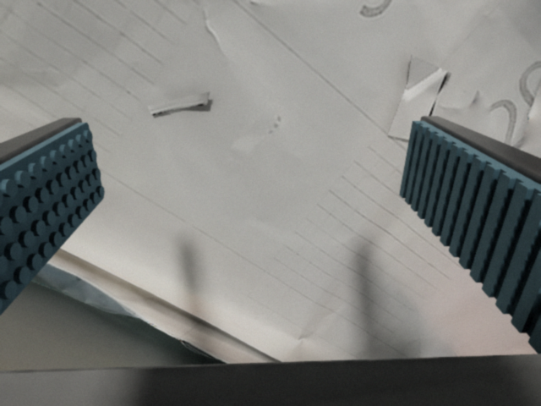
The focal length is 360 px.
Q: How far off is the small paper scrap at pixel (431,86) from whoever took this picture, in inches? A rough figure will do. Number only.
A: 7
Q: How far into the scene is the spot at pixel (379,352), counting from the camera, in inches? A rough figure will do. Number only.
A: 9
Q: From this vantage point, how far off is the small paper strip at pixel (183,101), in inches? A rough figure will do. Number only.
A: 6
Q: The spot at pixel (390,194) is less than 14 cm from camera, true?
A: nope
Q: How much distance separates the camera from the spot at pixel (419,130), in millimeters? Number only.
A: 92
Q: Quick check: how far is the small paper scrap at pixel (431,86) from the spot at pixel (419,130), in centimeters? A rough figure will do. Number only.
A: 9
